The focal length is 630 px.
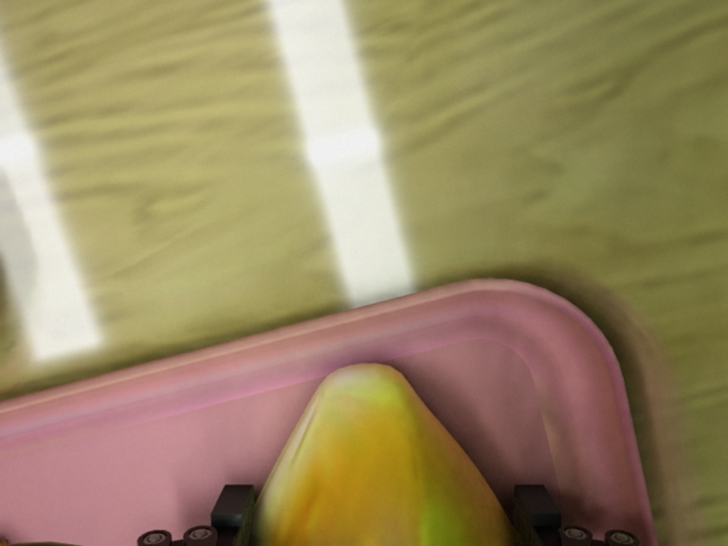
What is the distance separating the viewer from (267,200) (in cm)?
15.9

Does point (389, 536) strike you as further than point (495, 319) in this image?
No

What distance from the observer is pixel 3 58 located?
15.3 cm

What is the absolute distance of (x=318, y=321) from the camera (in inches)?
5.77

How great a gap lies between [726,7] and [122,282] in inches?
6.41

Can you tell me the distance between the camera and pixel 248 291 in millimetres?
163

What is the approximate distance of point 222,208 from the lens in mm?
159

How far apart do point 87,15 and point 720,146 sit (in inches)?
6.20

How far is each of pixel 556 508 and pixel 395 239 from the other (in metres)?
0.078

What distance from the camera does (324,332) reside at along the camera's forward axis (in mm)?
149

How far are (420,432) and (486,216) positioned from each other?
56 mm

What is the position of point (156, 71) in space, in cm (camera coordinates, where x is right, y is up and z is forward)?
(-5.0, 4.9, 15.3)

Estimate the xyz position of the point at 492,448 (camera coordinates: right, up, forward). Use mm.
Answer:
(34, -47, 167)

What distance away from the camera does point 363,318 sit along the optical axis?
0.481 feet

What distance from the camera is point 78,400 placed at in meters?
0.154

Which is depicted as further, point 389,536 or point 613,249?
point 613,249

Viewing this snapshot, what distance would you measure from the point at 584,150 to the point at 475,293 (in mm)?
46

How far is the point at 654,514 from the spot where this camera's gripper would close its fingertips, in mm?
75

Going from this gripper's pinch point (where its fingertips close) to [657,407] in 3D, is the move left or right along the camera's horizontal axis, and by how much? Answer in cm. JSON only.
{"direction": "right", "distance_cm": 7.3}

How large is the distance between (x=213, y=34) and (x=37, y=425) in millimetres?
108

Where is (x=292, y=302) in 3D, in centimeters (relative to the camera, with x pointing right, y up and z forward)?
(-1.9, -0.8, 16.4)

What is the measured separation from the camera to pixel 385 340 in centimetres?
16.0

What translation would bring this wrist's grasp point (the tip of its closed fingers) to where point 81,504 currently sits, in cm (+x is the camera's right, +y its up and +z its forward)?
(-8.2, 0.3, 0.0)
